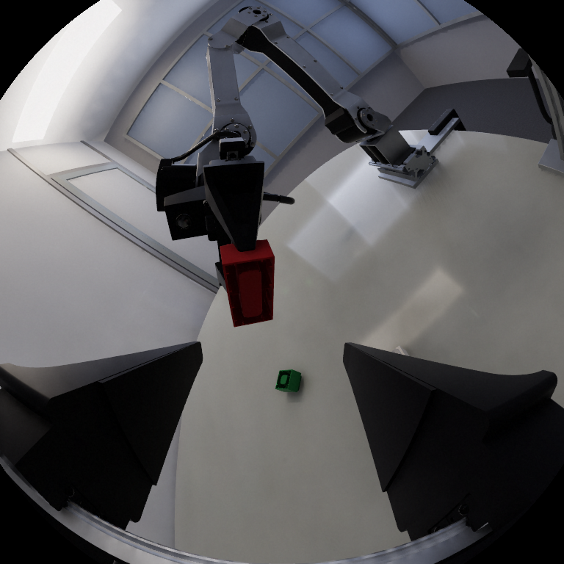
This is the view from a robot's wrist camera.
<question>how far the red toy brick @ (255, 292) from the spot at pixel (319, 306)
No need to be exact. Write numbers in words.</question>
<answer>Ten inches</answer>
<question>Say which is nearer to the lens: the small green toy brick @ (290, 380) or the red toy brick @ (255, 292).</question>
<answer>The red toy brick</answer>
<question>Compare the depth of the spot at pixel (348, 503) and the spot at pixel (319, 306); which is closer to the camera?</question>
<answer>The spot at pixel (348, 503)</answer>
